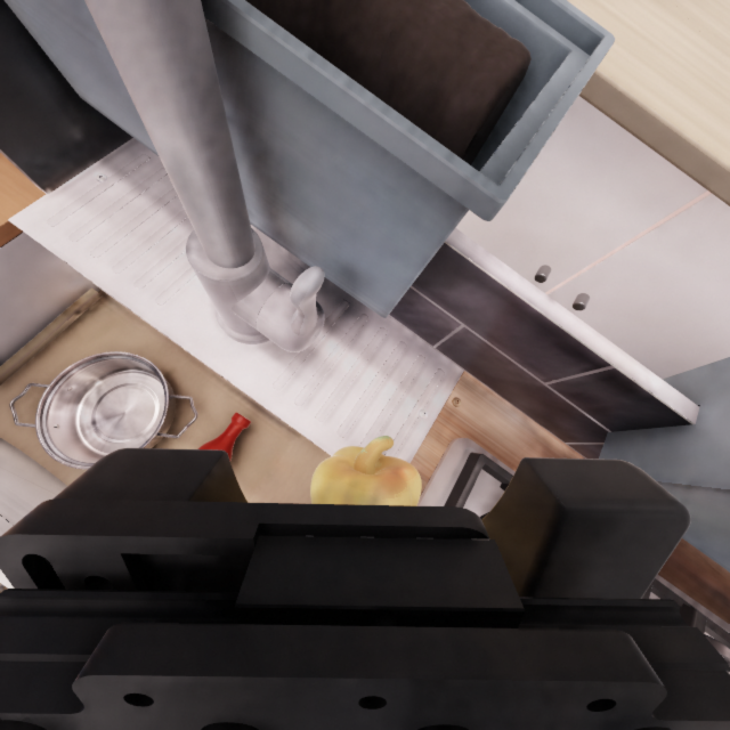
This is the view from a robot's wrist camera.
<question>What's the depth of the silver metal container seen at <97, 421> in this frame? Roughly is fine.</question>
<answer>Around 27 centimeters</answer>
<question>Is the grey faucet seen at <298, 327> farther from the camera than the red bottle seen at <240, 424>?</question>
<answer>No</answer>
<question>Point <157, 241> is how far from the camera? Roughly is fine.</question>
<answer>Around 22 centimeters</answer>
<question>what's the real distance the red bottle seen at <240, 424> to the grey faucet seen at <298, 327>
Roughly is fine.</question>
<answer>Around 15 centimeters</answer>
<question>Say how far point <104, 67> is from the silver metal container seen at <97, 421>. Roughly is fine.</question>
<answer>Around 26 centimeters</answer>
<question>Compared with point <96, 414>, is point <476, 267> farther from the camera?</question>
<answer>No</answer>
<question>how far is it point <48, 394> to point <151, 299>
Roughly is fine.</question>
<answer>Around 14 centimeters</answer>
